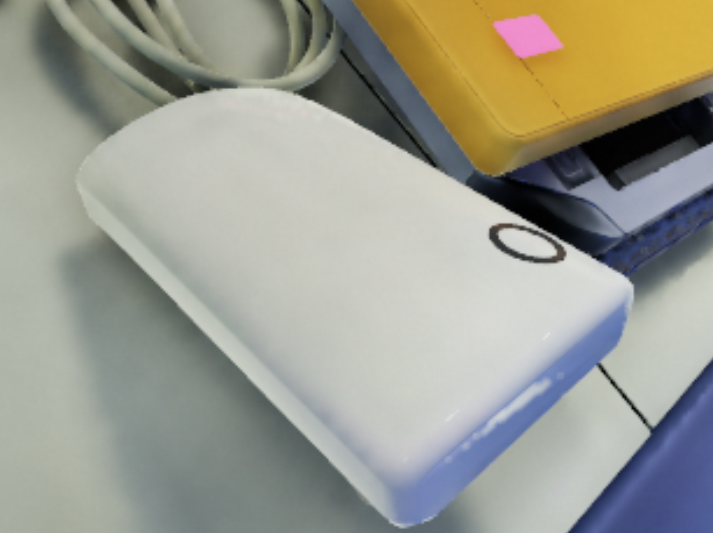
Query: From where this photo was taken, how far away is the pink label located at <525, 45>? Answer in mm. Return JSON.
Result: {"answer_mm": 160}
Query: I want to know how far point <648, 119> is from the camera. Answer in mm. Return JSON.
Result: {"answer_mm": 208}
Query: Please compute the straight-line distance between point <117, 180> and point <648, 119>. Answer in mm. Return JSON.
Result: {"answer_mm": 173}
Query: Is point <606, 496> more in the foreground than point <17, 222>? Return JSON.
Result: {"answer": false}
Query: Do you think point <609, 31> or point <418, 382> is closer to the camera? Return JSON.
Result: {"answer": "point <418, 382>"}
